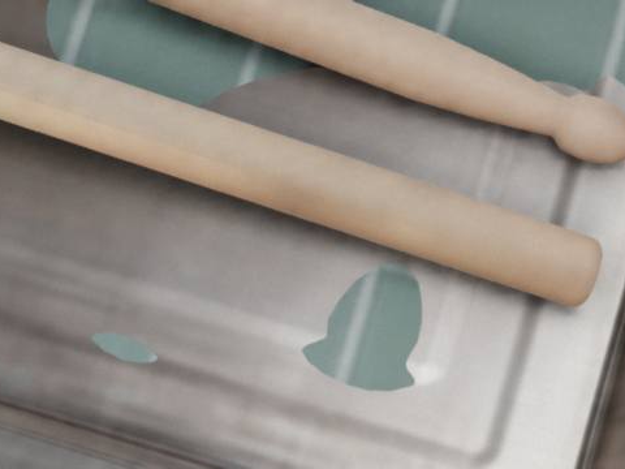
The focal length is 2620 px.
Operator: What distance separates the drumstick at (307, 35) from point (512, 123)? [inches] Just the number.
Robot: 1.9
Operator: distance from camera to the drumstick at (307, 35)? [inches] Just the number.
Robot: 22.3
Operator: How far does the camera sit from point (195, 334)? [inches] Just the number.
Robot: 22.0
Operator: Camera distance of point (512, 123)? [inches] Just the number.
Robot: 22.5
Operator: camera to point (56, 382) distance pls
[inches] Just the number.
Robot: 21.8
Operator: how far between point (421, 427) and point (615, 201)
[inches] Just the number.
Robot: 2.7
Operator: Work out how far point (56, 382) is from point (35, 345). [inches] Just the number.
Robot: 0.4
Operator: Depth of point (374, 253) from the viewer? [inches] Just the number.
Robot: 22.4
